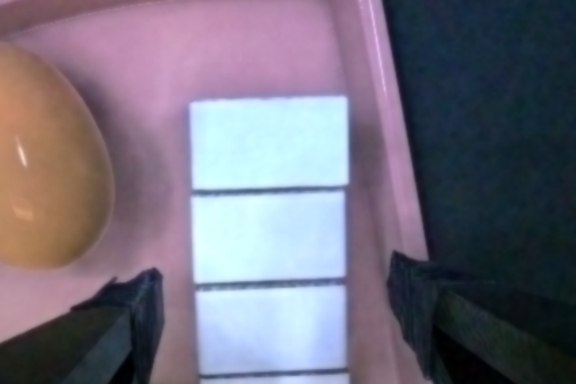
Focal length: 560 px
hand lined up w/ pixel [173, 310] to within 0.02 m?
nope
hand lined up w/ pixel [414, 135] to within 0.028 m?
nope
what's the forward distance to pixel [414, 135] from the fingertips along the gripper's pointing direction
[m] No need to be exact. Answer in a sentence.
The forward distance from the fingertips along the gripper's axis to pixel [414, 135] is 0.04 m.
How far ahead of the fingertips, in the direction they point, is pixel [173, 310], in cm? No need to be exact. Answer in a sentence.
Measured along the approach axis, the fingertips are short of pixel [173, 310] by 2 cm.
